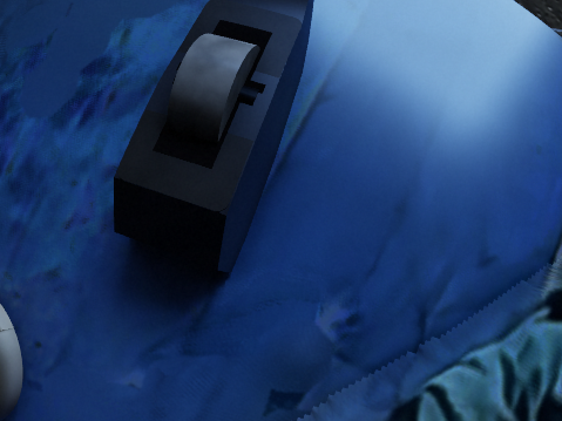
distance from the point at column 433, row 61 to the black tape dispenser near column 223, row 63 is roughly 5.2 inches
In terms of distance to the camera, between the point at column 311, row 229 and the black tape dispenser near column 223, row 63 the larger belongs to the point at column 311, row 229.
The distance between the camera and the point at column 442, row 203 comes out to 6.9 inches.
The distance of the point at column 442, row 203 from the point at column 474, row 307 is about 2.2 inches.
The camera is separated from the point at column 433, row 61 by 7.5 inches.
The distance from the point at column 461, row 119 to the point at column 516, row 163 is 1.6 inches.
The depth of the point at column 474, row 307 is 6.6 inches.
